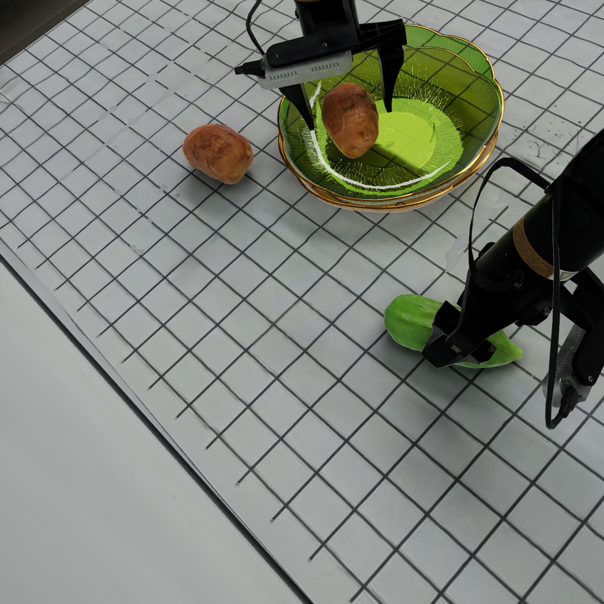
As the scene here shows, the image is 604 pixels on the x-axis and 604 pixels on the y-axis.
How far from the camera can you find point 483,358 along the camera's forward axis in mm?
505

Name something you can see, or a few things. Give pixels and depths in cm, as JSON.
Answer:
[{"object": "orange brown potato", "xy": [226, 157], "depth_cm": 72.6}]

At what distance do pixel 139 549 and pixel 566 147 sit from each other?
2.100 ft

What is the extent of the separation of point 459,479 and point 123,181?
541mm

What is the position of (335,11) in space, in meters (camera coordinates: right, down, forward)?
(0.031, -0.274, 0.606)

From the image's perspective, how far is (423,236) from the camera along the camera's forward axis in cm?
68.1

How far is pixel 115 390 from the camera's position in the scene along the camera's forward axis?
2.224 feet

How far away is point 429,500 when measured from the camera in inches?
21.51

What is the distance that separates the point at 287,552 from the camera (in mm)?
549

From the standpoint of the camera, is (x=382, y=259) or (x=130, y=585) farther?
(x=382, y=259)

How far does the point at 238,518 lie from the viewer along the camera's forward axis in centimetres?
57.3

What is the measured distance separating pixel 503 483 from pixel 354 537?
134 mm

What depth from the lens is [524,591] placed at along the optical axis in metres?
0.499

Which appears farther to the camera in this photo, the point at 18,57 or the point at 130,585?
the point at 18,57

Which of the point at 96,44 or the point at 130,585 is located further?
the point at 96,44

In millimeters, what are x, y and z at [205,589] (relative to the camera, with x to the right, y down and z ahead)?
(-40, 118, 264)

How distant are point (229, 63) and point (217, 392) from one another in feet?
1.602

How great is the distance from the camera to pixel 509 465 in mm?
547
